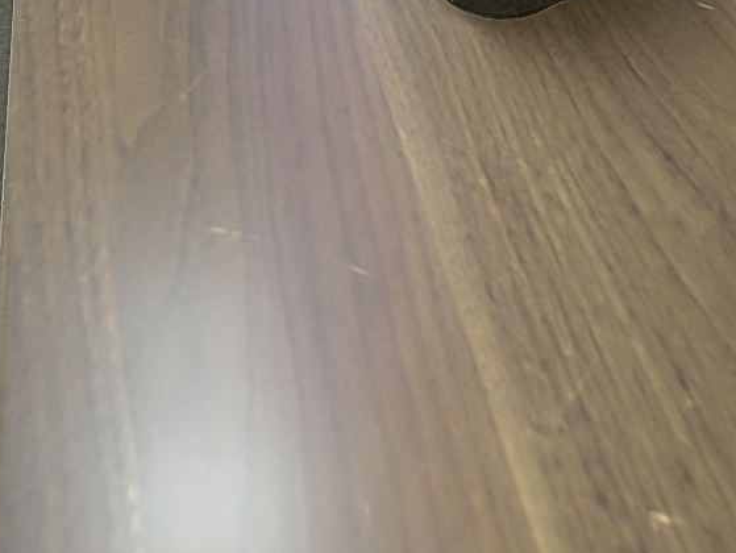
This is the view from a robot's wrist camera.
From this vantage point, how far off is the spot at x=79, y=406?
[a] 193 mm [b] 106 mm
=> a
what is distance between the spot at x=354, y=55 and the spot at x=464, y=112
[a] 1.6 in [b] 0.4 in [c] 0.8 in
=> a
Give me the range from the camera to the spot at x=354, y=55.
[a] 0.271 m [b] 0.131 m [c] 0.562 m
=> a
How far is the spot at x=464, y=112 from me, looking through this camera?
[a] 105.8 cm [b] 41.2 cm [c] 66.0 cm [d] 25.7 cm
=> d
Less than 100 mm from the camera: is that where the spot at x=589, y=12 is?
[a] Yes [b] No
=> b
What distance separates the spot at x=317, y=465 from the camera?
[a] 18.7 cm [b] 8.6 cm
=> a
